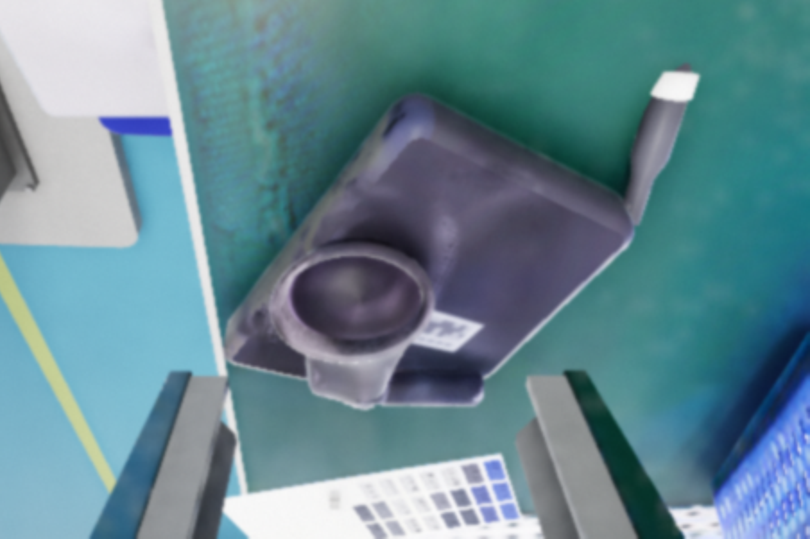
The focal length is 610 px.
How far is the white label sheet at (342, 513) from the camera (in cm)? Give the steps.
Physical size ≈ 16.1 cm
Endpoints: (240, 529), (512, 487)
Size in pixels = √((512 − 240)² + (529 − 487)²) = 275 px
Distance from the camera = focal length × physical size / size in pixels = 610 × 16.1 / 275 = 35.7 cm
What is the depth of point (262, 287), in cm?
19.9
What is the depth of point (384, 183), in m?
0.159
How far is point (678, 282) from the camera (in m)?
0.216
